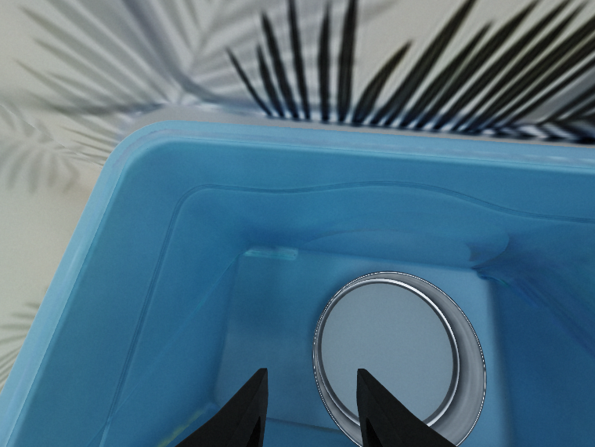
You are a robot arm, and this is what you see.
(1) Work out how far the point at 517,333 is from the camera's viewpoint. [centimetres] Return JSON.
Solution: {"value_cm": 22.1}
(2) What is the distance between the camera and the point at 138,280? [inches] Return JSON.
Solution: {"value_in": 5.9}
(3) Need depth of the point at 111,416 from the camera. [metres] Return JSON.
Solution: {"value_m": 0.139}
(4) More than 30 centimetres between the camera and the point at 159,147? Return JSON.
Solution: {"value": false}
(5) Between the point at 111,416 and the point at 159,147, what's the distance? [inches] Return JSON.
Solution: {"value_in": 5.8}
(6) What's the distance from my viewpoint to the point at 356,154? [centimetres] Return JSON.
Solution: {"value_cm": 12.6}
